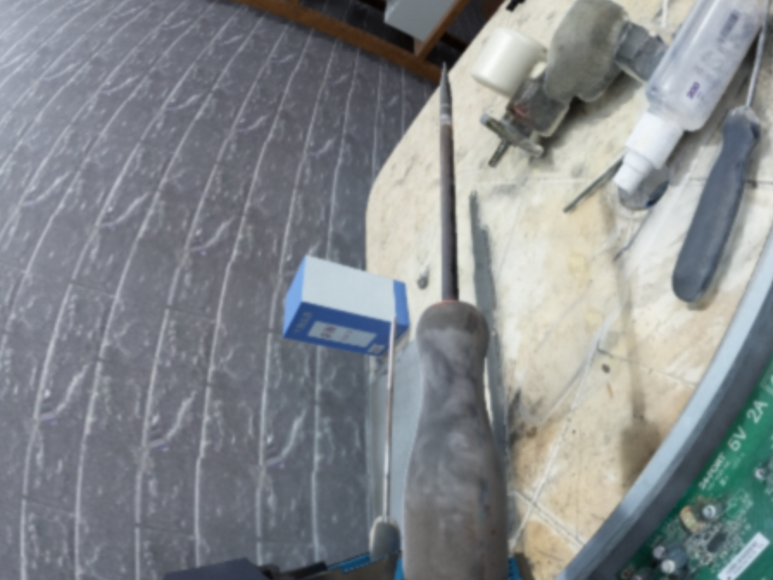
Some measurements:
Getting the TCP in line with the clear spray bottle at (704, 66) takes 14.1 centimeters right and 23.3 centimeters up.
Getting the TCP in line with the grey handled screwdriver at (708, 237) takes 12.9 centimeters right and 13.4 centimeters up.
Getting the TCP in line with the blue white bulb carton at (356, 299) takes 9.9 centimeters left and 11.0 centimeters up.
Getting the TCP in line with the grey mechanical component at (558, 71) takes 7.9 centimeters right and 27.3 centimeters up.
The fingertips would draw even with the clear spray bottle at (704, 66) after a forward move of 3.7 centimeters.
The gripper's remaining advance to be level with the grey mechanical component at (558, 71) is 12.8 centimeters.
